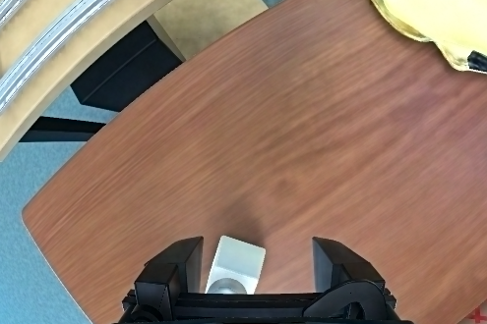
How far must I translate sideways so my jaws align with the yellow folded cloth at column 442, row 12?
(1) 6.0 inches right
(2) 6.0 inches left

(1)

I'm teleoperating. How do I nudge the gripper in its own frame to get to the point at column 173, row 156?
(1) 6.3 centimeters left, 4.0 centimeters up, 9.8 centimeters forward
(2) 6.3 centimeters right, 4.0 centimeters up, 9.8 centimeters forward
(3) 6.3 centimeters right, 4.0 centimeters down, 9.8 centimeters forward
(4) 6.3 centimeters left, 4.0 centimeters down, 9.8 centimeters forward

(1)

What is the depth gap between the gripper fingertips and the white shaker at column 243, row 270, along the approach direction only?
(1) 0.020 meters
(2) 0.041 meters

(2)

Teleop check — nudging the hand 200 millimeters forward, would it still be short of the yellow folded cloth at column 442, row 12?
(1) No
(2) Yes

(1)

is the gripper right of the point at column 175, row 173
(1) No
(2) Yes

(2)

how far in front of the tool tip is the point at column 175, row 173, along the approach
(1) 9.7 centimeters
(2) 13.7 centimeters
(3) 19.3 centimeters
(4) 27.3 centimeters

(1)

